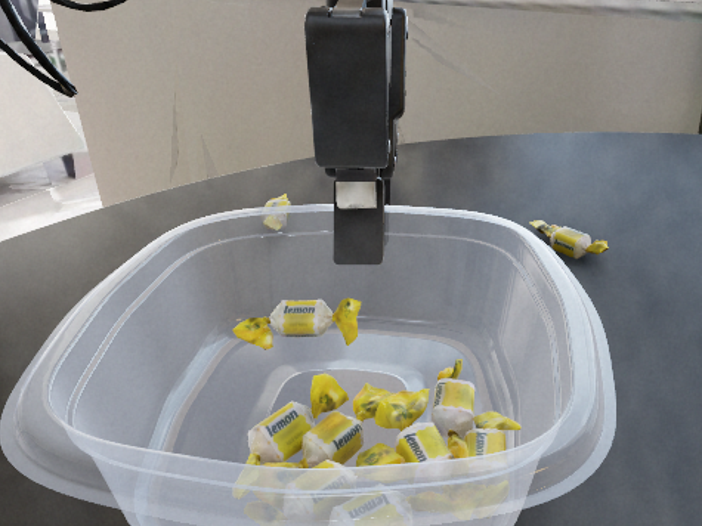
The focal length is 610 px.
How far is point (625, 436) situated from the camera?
22.0 cm

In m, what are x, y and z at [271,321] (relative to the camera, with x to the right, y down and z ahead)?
(-0.035, 0.026, 0.279)

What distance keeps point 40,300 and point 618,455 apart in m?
0.277

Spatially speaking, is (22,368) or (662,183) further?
(662,183)

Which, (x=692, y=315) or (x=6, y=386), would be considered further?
(x=692, y=315)

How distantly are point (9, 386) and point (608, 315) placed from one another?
264 millimetres

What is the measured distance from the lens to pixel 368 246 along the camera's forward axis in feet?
0.861

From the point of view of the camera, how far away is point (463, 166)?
0.475 m

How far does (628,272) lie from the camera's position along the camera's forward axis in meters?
0.322

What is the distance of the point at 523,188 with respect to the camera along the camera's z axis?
1.416ft

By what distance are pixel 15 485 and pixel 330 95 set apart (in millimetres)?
169

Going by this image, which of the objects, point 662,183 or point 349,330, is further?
point 662,183

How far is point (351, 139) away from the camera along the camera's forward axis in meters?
0.224

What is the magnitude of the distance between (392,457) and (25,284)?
232 millimetres

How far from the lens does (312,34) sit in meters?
0.201

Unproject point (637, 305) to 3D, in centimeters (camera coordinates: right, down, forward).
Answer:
(14.2, 2.1, 29.4)

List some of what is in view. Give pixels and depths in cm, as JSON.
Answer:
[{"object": "sweet", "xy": [418, 438], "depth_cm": 20.5}]

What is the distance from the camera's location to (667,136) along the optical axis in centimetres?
52.8
